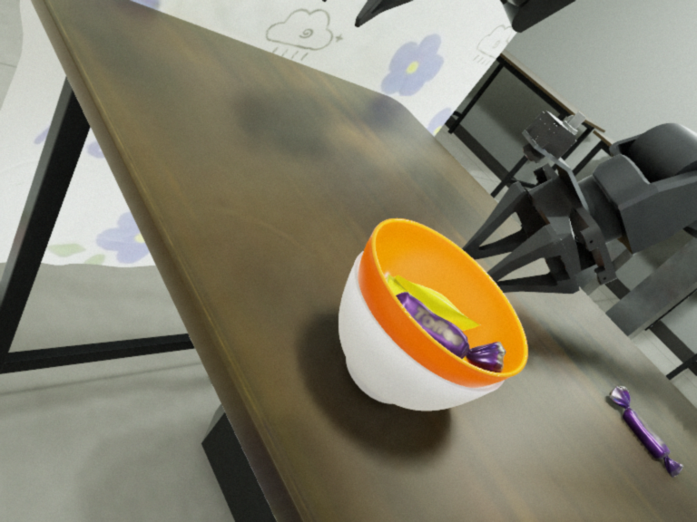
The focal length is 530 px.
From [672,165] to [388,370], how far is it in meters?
0.283

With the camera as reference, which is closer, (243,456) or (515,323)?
(515,323)

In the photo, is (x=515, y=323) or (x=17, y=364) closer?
(x=515, y=323)

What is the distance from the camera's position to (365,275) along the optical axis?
295mm

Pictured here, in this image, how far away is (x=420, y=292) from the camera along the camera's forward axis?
32.6cm

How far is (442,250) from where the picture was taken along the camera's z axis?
367 millimetres

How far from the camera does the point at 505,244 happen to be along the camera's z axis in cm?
49.2

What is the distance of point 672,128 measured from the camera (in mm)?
428

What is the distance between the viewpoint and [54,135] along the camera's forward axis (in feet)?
1.919

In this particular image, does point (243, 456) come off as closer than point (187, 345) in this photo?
Yes

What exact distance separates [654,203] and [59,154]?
591 millimetres

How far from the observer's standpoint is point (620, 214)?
406mm

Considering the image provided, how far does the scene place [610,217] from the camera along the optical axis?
42.1 cm

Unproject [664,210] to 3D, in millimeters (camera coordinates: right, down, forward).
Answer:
(241, -38, 407)

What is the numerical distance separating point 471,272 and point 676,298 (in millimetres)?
540

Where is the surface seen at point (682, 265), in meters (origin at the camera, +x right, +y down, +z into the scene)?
(0.460, 0.007, 0.737)

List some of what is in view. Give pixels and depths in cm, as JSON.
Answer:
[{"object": "white bowl", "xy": [369, 362], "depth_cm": 29.5}, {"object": "purple candy", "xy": [662, 452], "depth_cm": 48.4}]
